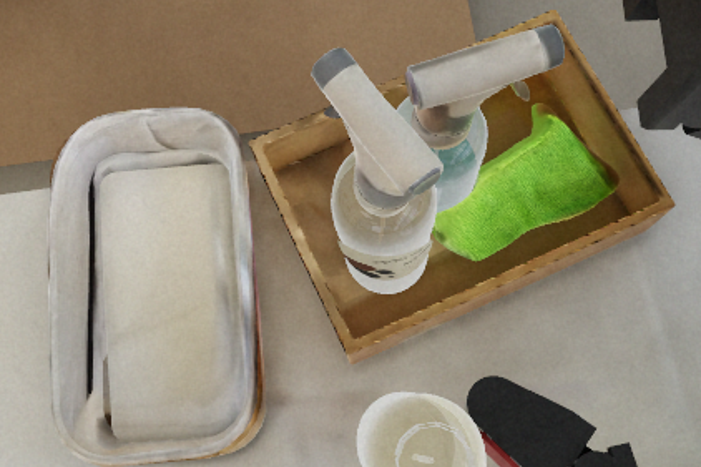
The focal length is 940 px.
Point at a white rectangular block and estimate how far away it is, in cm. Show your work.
Pixel: (156, 235)
Edges: (161, 168), (180, 438)
Apparent size = sqrt((180 - 161)^2 + (438 - 168)^2) = 271 px
Real size ≈ 18.3 cm
Distance = focal length * real size / apparent size = 940 * 18.3 / 271 = 63.5 cm
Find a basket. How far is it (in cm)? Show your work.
Pixel: (68, 388)
Edges: (136, 109), (163, 461)
Apparent size = sqrt((163 - 136)^2 + (461 - 109)^2) = 353 px
Real size ≈ 22.6 cm
Distance = focal length * real size / apparent size = 940 * 22.6 / 353 = 60.2 cm
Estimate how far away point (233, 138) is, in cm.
61.9
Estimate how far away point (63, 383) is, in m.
0.584
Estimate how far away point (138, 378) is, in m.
0.616
